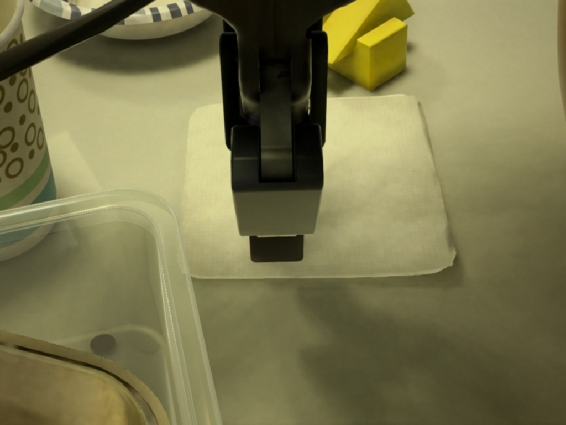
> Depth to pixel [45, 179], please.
37.6 centimetres
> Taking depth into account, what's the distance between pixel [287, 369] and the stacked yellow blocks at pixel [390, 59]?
19.8 centimetres
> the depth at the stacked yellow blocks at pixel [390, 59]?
45.2 centimetres
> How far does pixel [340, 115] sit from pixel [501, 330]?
15.3 centimetres
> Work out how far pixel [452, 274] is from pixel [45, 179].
19.1 centimetres
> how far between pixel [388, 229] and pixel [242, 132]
15.6 centimetres
